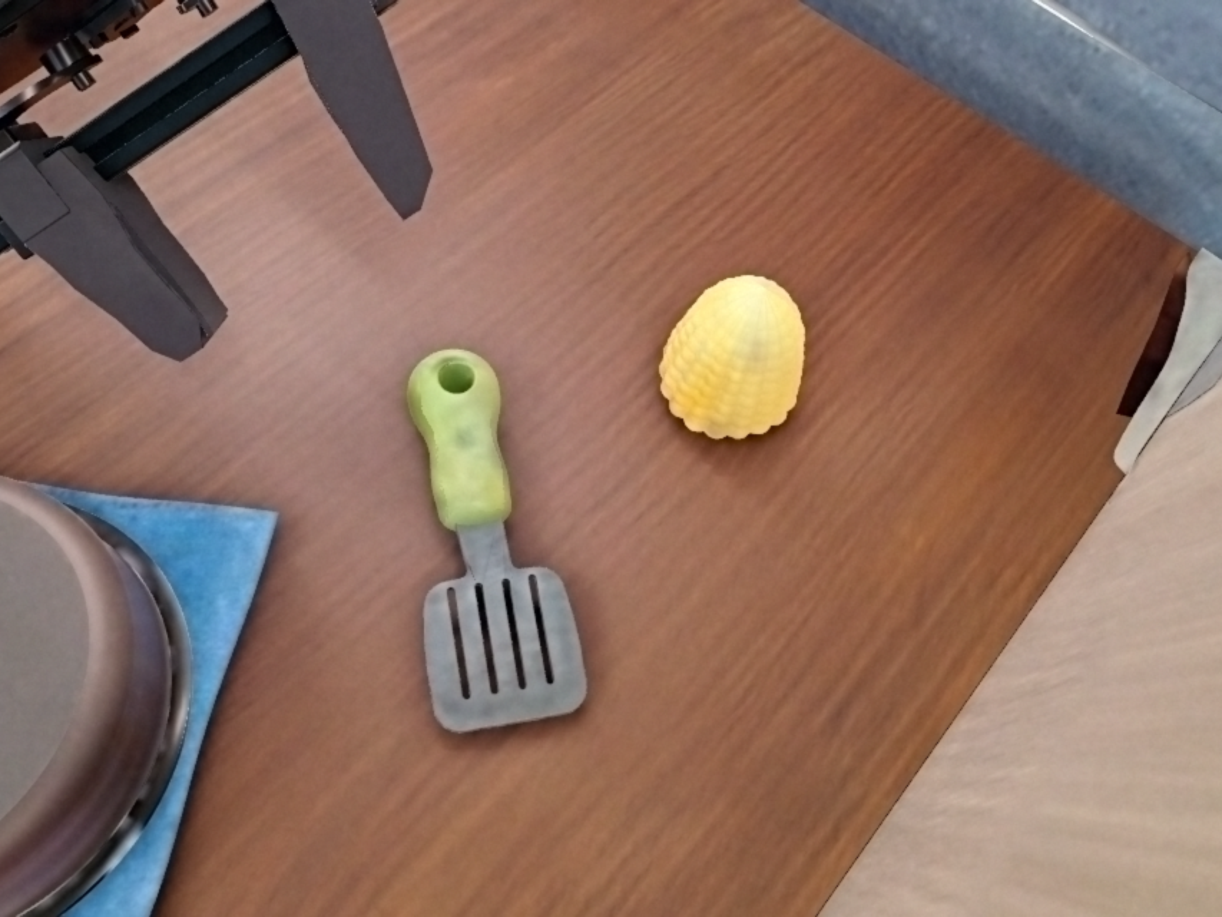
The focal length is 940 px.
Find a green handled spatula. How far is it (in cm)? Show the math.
Location: (464, 406)
Opposite edges: (449, 349), (514, 723)
Size in the image = sqrt((514 - 449)^2 + (723 - 349)^2) = 380 px
True size ≈ 8.9 cm
Distance = focal length * true size / size in the image = 940 * 8.9 / 380 = 22.0 cm
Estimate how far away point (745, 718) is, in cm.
21.3
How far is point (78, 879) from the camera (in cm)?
18.2
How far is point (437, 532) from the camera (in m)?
0.23
